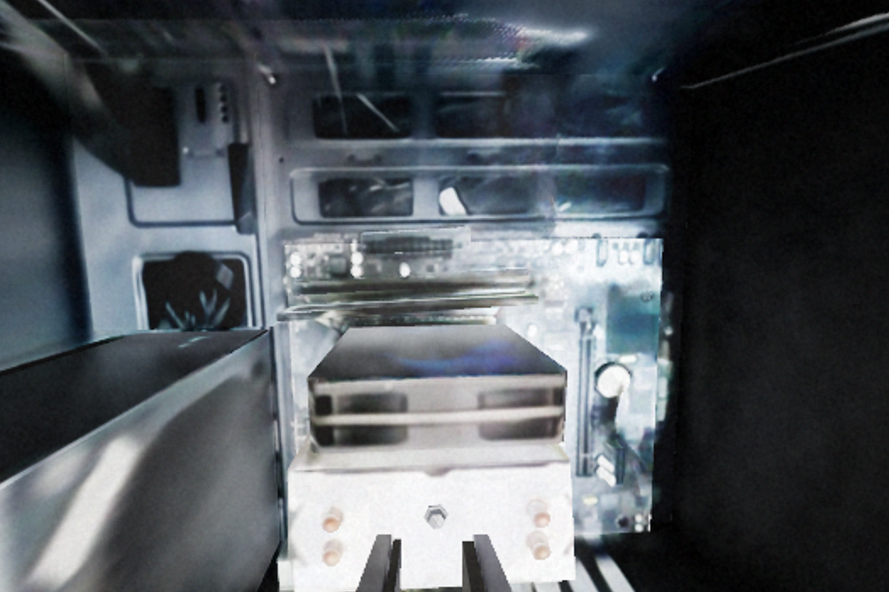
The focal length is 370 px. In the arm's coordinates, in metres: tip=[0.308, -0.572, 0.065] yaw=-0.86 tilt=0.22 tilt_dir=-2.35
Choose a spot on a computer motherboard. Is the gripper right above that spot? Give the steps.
Computer motherboard: pixel (403, 366)
Where the gripper would land: (430, 529)
Error right in the picture ~ -0.009 m
Error up in the picture ~ 0.046 m
Picture right, in the arm's axes = (cos(yaw), sin(yaw)) = (cos(-0.86), sin(-0.86)) = (0.652, -0.758)
Picture up, in the arm's axes = (-sin(yaw), cos(yaw)) = (0.758, 0.652)
Move = error right * picture right + error up * picture up = -0.009 * (0.652, -0.758) + 0.046 * (0.758, 0.652) = (0.029, 0.037) m
Target = tip + move = (0.308, -0.572) + (0.029, 0.037) = (0.337, -0.535) m
Length of the move = sqrt(0.029**2 + 0.037**2) = 0.047 m
Lined up (within 0.02 m)? 0.047 >= 0.02, so no
